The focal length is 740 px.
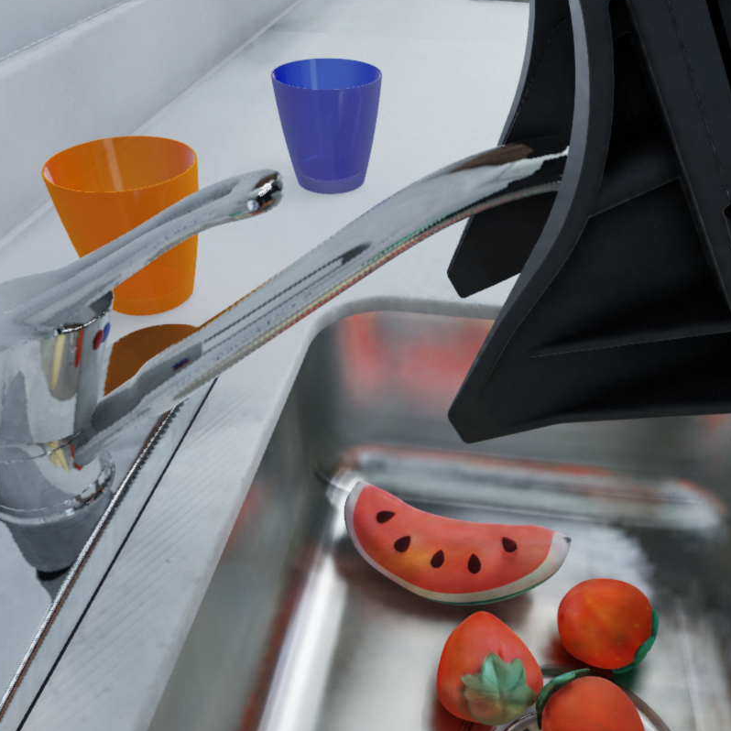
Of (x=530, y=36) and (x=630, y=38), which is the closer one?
(x=630, y=38)

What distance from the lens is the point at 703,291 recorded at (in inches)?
6.41

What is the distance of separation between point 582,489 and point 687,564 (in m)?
0.080

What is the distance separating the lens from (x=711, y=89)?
0.402ft

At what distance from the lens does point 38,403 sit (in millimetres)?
236

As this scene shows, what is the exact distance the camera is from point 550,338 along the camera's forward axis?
179 mm

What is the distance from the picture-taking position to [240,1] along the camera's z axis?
2.813ft

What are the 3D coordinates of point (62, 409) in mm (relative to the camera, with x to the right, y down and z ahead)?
(-98, 14, 244)

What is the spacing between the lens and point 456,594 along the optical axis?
41.6 centimetres

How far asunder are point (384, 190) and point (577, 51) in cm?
42.0

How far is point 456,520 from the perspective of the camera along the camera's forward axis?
1.427ft

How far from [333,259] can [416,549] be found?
0.790 feet

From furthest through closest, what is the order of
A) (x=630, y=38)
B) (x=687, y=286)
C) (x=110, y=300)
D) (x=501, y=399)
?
1. (x=110, y=300)
2. (x=501, y=399)
3. (x=687, y=286)
4. (x=630, y=38)

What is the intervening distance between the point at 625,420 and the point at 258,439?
9.88 inches

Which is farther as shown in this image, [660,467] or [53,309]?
[660,467]

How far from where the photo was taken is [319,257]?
0.231m

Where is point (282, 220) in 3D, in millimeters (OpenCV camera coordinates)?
(-57, -100, 511)

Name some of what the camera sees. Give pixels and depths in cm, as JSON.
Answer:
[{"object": "red toy watermelon slice", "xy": [455, 567], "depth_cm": 41.5}, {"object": "blue cup", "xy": [336, 110], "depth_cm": 49.6}, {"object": "silver sink tap", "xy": [330, 267], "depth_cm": 22.7}, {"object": "red toy fruit", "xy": [603, 639], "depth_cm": 38.2}, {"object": "red toy strawberry", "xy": [597, 726], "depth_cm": 34.2}]
